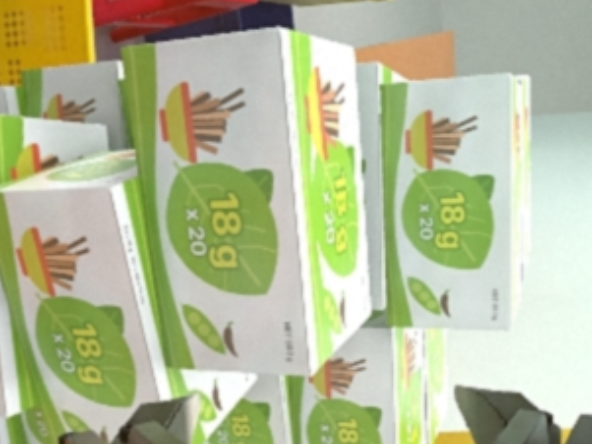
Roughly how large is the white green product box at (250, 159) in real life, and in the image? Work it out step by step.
Real size ≈ 13.8 cm
Endpoints: (234, 33), (279, 374)
Size in the image = √((279 - 234)² + (374 - 33)²) = 344 px
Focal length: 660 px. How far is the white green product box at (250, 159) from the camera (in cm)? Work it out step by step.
Distance from the camera = focal length · real size / size in the image = 660 · 13.8 / 344 = 26.5 cm
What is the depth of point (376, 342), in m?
0.408
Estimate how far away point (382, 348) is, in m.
0.407
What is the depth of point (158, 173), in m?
0.277
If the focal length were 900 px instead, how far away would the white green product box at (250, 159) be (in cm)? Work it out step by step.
Distance from the camera = focal length · real size / size in the image = 900 · 13.8 / 344 = 36.1 cm
